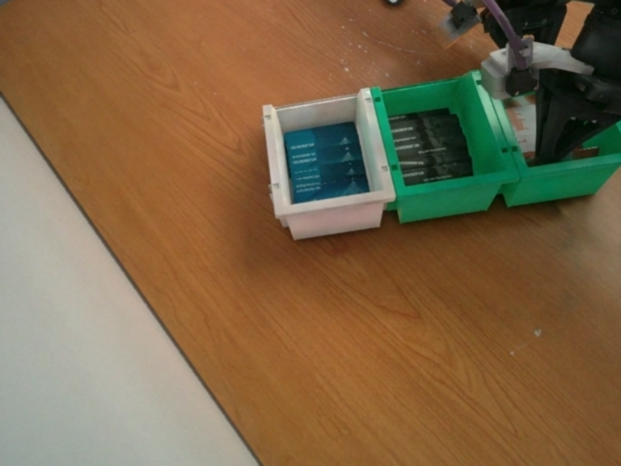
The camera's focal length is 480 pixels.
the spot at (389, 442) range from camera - 0.448 m
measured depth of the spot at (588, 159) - 0.467 m
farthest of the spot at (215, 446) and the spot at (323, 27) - The spot at (323, 27)
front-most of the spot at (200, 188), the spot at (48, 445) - The spot at (48, 445)
